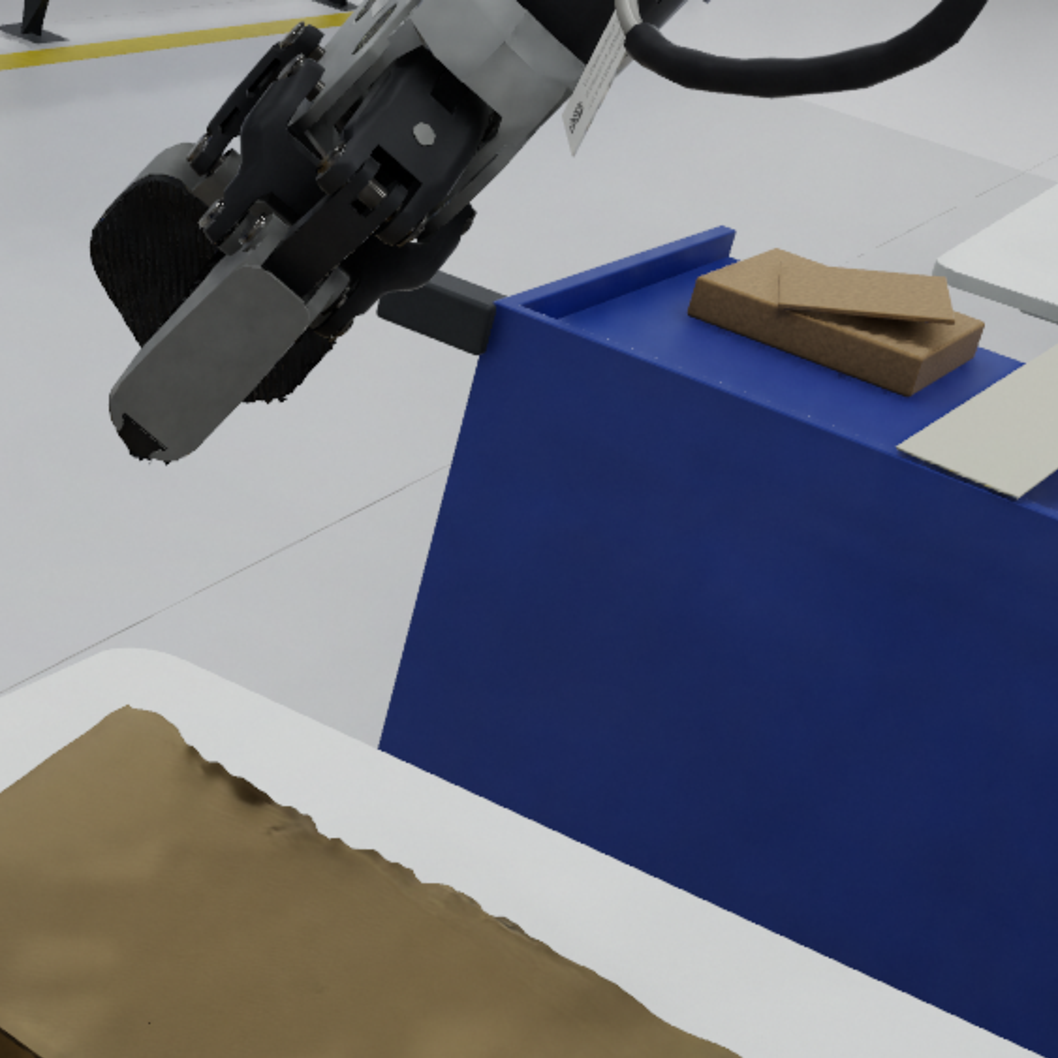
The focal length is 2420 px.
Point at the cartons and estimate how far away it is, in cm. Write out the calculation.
Location: (895, 320)
Edges: (721, 268), (975, 353)
Span in the image = √((975 - 721)² + (353 - 268)²) = 268 px
Physical span ≈ 19.5 cm
Distance from the camera = focal length · physical span / span in the image = 2420 · 19.5 / 268 = 176.1 cm
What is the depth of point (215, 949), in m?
0.68
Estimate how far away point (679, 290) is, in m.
1.77
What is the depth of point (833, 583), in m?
1.49
